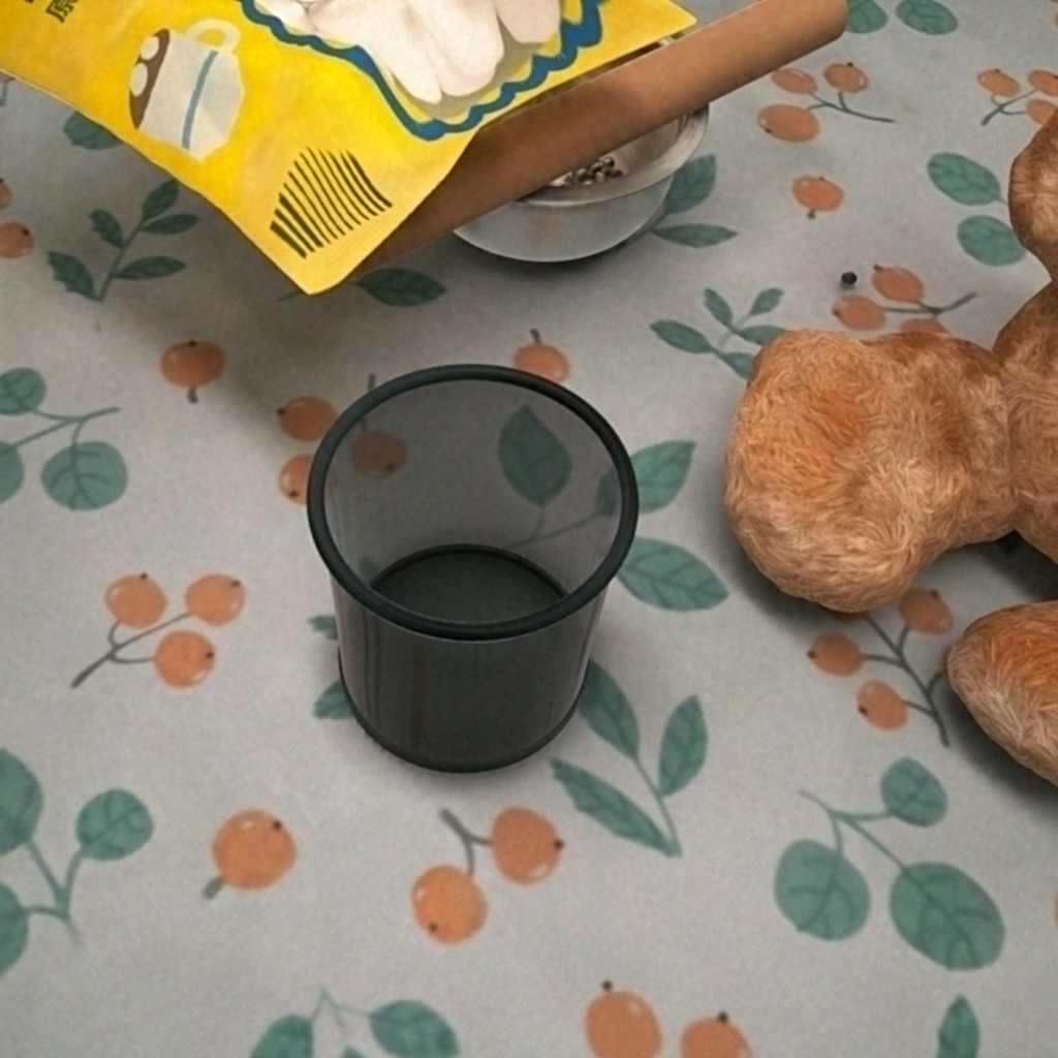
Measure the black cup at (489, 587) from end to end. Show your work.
Real size: about 12.8 cm
Edge pixels: (444, 364), (524, 758)
Size in the image = sqrt((524 - 444)^2 + (758 - 364)^2) = 402 px
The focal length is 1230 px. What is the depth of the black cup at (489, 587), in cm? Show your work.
Distance = focal length * real size / size in the image = 1230 * 12.8 / 402 = 39.2 cm
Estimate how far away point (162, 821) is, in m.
0.38
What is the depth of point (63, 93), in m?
0.37
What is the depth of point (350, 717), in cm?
40.5
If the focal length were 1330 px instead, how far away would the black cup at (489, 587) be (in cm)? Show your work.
Distance = focal length * real size / size in the image = 1330 * 12.8 / 402 = 42.3 cm
